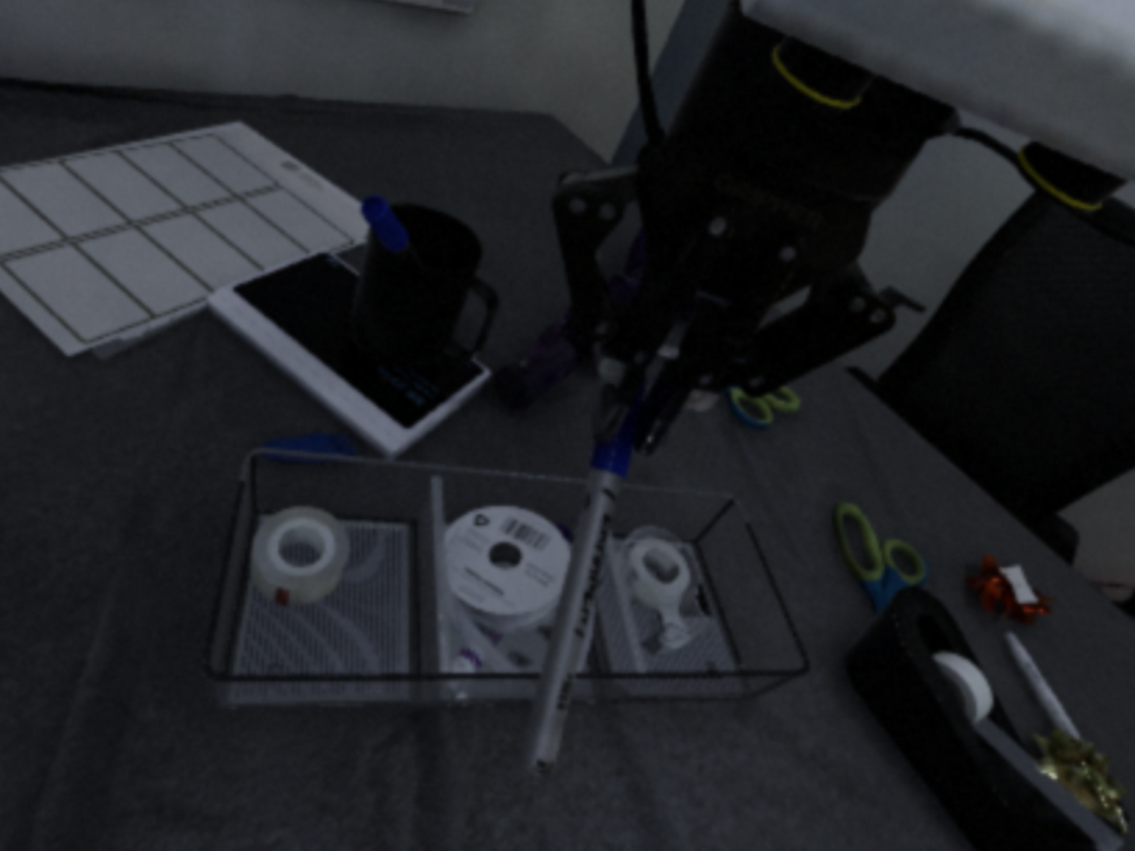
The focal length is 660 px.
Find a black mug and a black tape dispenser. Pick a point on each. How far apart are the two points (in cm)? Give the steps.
Black mug: pixel (382, 321), depth ≈ 47.3 cm
Black tape dispenser: pixel (1008, 782), depth ≈ 39.7 cm
Offset in the image plane ≈ 48.4 cm
Depth offset = 47.3 − 39.7 = 7.6 cm
Distance = √(offset in the image plane² + depth offset²) = √(48.4² + 7.6²) = 49.0 cm
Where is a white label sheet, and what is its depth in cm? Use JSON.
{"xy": [190, 237], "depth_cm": 55.9}
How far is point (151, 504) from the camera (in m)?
0.386
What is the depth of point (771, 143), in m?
0.185
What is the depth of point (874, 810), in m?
0.403
